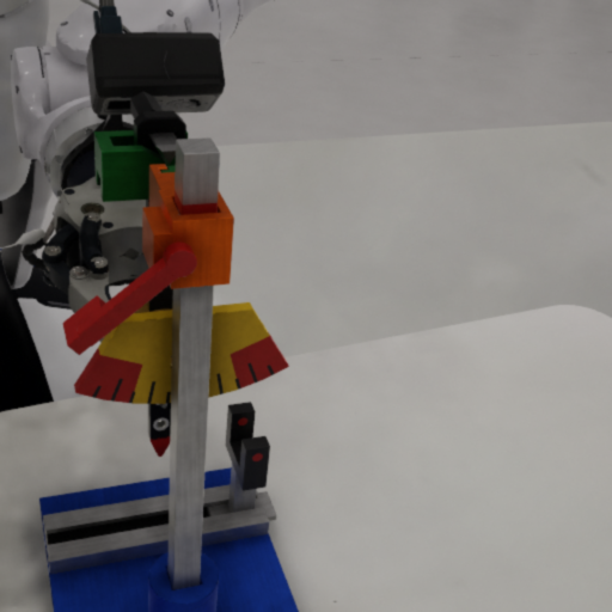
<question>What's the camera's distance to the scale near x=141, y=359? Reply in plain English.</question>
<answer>39.4 centimeters, roughly.</answer>
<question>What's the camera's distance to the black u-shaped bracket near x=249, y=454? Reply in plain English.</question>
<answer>50.6 centimeters, roughly.</answer>
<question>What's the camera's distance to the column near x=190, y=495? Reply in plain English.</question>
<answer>42.9 centimeters, roughly.</answer>
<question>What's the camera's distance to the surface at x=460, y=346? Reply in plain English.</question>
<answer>76.2 centimeters, roughly.</answer>
